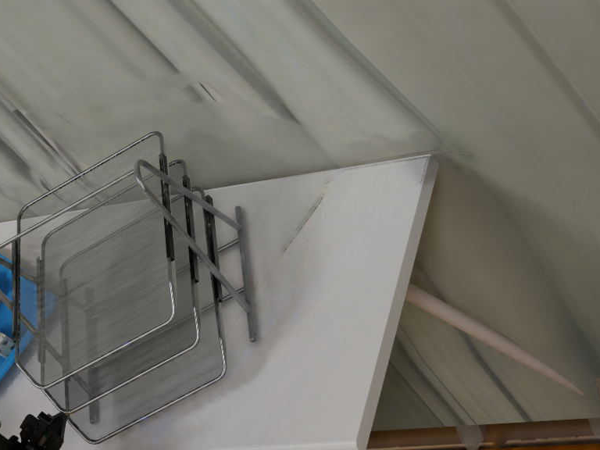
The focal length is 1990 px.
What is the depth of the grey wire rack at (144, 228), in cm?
291.3
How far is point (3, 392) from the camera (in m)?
3.004
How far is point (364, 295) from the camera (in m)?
2.664
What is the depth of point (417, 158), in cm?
275.3
